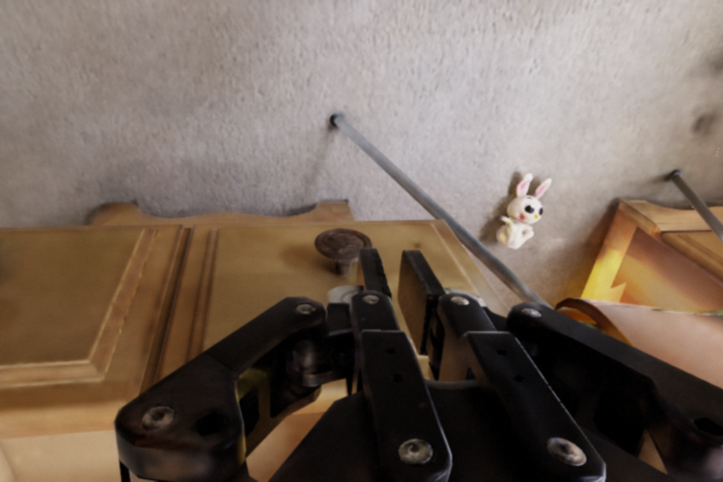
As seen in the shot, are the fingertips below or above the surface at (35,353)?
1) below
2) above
2)
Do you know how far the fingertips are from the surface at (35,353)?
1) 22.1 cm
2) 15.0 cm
2)
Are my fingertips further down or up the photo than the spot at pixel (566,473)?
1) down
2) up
2)
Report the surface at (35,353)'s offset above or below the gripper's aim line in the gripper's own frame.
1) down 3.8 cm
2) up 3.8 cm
1)
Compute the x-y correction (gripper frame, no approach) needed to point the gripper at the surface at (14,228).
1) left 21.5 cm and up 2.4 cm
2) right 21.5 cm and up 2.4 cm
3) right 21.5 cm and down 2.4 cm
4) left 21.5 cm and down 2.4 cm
4)
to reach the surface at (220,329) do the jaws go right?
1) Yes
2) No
2)
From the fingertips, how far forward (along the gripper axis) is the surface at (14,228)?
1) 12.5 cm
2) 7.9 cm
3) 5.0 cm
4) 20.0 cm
1)
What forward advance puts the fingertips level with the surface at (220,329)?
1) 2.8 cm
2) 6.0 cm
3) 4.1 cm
1)
